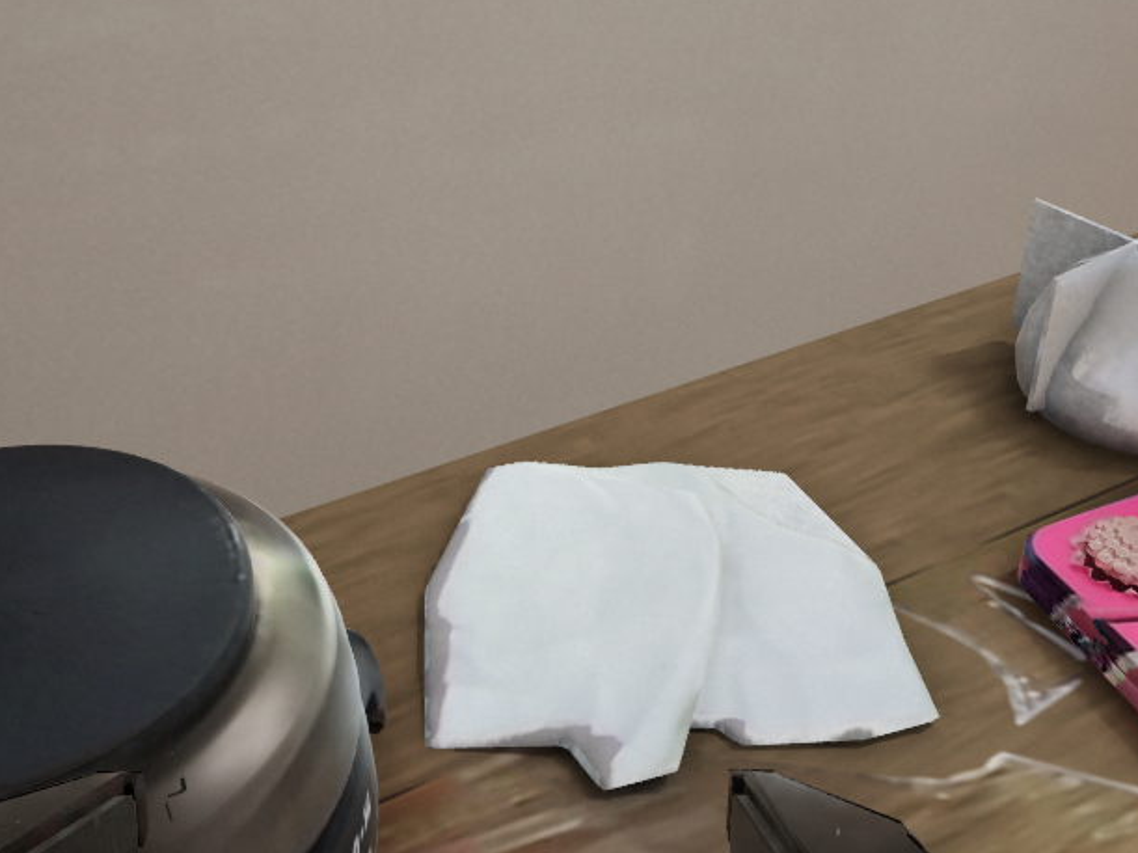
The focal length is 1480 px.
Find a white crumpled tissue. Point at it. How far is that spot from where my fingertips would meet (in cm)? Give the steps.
Where the fingertips would meet: pixel (436, 795), depth ~ 11.1 cm
White crumpled tissue: pixel (598, 673), depth ~ 37.2 cm
Ahead = object depth - fingertip depth = 37.2 - 11.1 = 26.1 cm
Right of the fingertips ~ 1.9 cm
Down from the fingertips ~ 4.3 cm
Distance = sqrt(ahead**2 + right**2 + down**2) = sqrt(26.1**2 + 1.9**2 + 4.3**2) = 26.5 cm
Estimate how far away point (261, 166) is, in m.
0.706
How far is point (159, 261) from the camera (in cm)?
70.2
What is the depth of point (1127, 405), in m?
0.458
